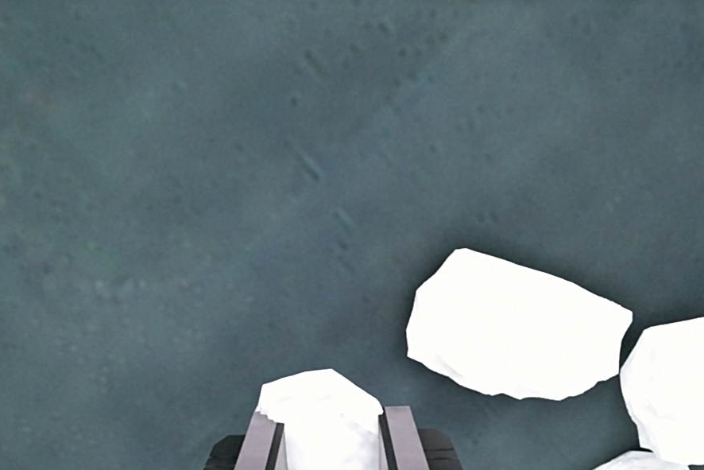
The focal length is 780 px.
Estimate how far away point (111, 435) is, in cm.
21.1
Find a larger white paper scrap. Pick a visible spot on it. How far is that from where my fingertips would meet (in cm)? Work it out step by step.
Where the fingertips would meet: pixel (333, 467), depth ≈ 15.3 cm
Larger white paper scrap: pixel (489, 306), depth ≈ 18.1 cm
Ahead = object depth - fingertip depth = 18.1 - 15.3 = 2.8 cm
Right of the fingertips ≈ 3.4 cm
Down from the fingertips ≈ -3.2 cm
Total distance = √(ahead² + right² + down²) = √(2.8² + 3.4² + (-3.2)²) = 5.4 cm
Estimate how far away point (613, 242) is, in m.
0.192
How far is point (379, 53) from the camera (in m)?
0.167
